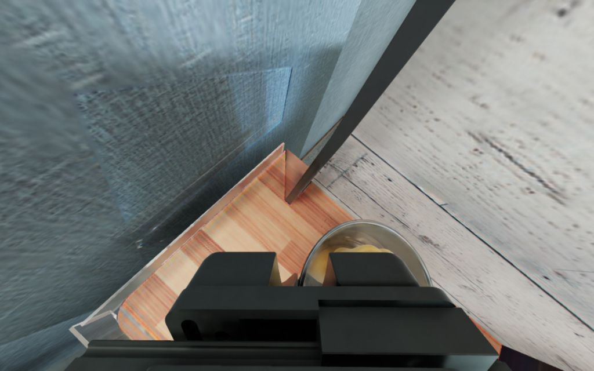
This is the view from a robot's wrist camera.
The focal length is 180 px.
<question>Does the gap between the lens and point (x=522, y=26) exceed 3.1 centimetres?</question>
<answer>yes</answer>
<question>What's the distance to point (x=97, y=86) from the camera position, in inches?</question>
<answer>approximately 4.1 inches</answer>
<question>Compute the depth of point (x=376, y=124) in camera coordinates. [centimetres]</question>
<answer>approximately 12.4 centimetres</answer>
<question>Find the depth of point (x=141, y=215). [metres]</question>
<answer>approximately 0.213 metres</answer>
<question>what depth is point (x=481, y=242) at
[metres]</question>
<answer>approximately 0.137 metres</answer>
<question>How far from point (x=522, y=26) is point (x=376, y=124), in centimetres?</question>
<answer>approximately 6.8 centimetres</answer>
